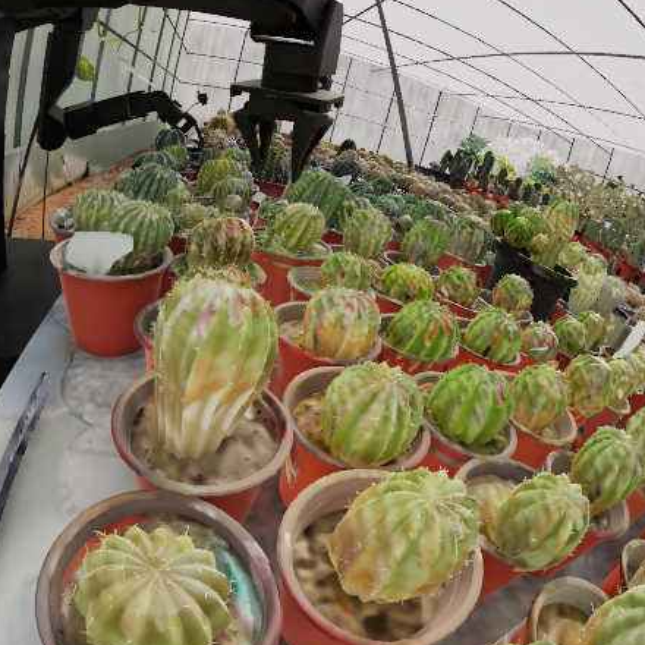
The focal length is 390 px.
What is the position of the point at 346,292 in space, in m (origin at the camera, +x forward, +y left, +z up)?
(0.307, -0.019, 0.023)

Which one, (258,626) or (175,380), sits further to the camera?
(175,380)

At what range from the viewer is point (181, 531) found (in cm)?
14.5

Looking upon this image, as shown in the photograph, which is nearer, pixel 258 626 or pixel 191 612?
pixel 191 612

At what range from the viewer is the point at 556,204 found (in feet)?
1.876

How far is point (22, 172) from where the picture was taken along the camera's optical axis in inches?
41.71

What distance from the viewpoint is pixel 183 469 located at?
0.591 feet

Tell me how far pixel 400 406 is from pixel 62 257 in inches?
13.01

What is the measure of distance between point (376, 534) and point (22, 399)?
0.985ft

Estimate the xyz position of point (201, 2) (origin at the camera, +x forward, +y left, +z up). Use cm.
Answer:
(23.5, 9.2, 26.2)

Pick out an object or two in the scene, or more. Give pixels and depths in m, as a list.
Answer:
- potted cactus [553,236]: 0.578 m

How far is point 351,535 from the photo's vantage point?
0.447ft

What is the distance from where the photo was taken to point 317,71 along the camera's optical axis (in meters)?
0.304

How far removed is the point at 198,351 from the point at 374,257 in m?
0.394

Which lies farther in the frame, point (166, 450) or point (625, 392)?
point (625, 392)

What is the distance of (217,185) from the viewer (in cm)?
54.7

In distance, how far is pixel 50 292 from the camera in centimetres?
75.1

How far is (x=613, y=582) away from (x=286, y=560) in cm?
22.7
